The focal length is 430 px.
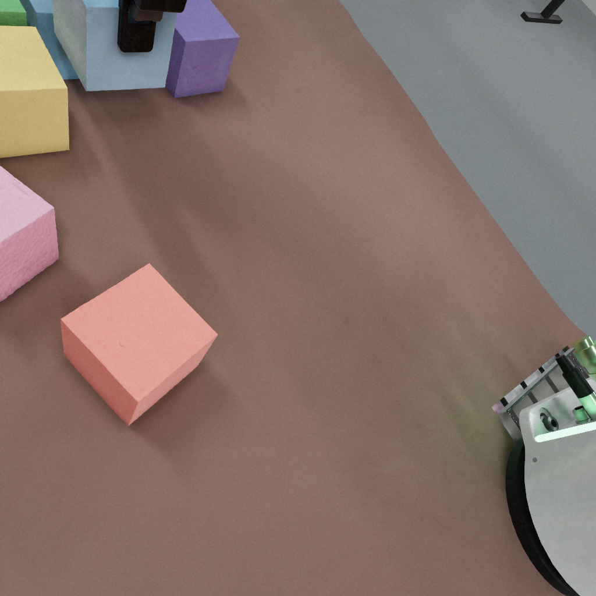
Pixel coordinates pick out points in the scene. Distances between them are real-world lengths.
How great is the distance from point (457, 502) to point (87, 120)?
440 mm

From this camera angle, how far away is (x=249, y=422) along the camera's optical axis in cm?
30.8

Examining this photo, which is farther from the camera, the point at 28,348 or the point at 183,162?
the point at 183,162

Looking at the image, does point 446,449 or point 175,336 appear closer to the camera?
point 175,336

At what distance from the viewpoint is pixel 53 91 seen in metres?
0.295

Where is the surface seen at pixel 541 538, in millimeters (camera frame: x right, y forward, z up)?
(189, 336, -186)

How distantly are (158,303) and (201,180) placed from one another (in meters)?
0.172

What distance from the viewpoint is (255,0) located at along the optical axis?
1.839 ft

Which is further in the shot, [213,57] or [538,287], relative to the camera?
[538,287]

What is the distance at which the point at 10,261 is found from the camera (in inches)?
10.04

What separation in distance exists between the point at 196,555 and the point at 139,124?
346 mm

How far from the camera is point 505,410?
1.326 feet

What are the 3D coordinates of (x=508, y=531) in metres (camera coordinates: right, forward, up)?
(0.173, 0.355, -0.192)

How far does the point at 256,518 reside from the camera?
0.922 ft

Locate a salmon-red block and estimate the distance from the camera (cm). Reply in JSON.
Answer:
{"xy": [131, 357], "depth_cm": 23.5}

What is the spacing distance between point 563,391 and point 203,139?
42.1 centimetres

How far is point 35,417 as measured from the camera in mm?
256

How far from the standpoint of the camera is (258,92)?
0.478 metres
